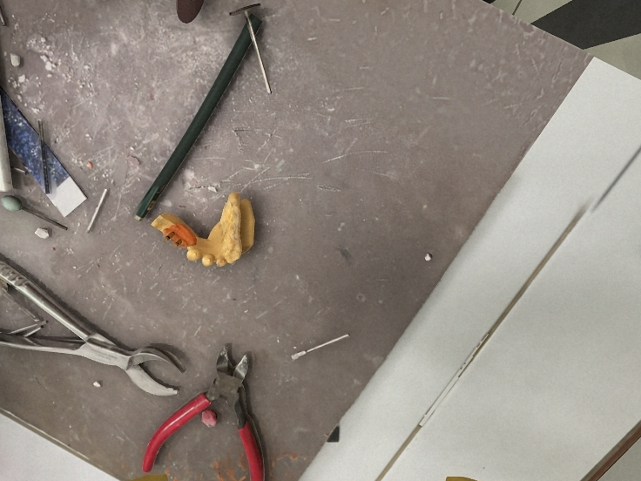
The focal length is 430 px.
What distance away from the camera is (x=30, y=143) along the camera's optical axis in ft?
0.840

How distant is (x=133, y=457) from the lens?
32.1 centimetres

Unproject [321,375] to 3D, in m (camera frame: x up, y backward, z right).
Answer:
(-0.086, -0.279, 0.000)

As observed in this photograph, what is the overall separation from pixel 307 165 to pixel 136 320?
0.158 m

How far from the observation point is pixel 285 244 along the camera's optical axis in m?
0.256

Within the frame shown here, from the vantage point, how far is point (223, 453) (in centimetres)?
30.9

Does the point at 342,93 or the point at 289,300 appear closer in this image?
the point at 342,93

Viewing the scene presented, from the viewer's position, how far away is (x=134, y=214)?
0.254 meters

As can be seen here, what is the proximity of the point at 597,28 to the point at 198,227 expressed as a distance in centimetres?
46.1

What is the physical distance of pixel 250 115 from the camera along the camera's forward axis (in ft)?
0.775

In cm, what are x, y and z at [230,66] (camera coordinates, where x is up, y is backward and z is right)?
(9.1, -22.2, -4.8)

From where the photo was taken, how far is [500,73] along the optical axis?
0.705 ft

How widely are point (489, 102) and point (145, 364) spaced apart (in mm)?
268

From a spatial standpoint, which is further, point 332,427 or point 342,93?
point 332,427

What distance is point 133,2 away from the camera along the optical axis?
22.6 centimetres

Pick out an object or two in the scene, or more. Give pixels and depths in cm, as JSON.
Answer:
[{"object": "blue speckled strip", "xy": [29, 154], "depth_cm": 25.8}, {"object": "yellow dental cast", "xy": [221, 251], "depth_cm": 24.5}]

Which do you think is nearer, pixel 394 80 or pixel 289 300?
pixel 394 80

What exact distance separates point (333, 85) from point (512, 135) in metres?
0.095
